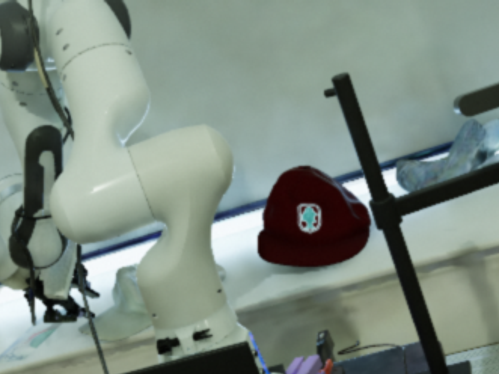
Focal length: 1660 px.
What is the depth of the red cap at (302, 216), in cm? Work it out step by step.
Physical size: about 18.4 cm
Edges: (262, 216), (370, 216)
Size in the image = 370 - 262 = 108 px
Distance from the camera = focal length * physical size / size in the image = 1660 * 18.4 / 108 = 282.8 cm
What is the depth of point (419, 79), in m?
2.94
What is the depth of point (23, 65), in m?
2.40
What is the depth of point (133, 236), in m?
3.15
